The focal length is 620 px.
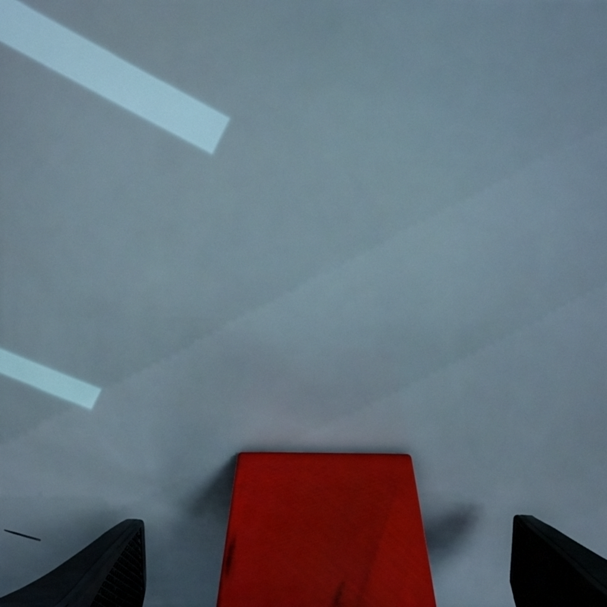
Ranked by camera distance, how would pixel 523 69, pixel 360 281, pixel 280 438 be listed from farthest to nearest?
pixel 280 438
pixel 360 281
pixel 523 69

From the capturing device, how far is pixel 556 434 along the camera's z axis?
6.70 inches

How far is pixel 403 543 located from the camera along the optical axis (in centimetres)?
14.9

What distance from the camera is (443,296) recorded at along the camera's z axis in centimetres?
14.6

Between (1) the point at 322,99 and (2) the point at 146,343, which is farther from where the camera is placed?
(2) the point at 146,343

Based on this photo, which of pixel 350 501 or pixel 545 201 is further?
pixel 350 501

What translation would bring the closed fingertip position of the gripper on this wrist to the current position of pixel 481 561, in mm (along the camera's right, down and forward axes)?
(51, 15, 32)

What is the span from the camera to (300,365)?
0.158 metres

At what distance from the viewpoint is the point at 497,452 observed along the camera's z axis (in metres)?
0.174

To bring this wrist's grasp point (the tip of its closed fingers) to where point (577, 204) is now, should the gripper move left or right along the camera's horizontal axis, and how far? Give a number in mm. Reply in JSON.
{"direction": "right", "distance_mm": 52}

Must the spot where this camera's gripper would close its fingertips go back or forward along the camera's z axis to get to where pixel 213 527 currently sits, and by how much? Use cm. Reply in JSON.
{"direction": "forward", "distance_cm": 2.4}

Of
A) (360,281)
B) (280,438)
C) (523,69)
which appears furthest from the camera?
(280,438)

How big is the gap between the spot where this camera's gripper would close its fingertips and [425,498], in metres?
0.035

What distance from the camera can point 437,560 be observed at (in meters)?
0.202

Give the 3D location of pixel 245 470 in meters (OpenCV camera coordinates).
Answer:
(-0.016, 0.045, 0.168)

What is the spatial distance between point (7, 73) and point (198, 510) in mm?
131

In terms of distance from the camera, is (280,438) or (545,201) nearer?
(545,201)

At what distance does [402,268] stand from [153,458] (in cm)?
9.1

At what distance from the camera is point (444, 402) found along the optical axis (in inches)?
6.45

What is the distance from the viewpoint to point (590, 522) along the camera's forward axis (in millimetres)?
191

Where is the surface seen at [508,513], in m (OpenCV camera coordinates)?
(0.063, 0.064, 0.189)

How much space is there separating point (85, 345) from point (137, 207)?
4.2cm

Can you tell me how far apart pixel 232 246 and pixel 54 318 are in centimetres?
4.9

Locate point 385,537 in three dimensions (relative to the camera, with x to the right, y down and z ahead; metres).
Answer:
(0.020, 0.057, 0.150)

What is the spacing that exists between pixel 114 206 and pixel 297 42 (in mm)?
52

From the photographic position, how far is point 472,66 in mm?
118

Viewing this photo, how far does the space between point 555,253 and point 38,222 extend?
0.116 meters
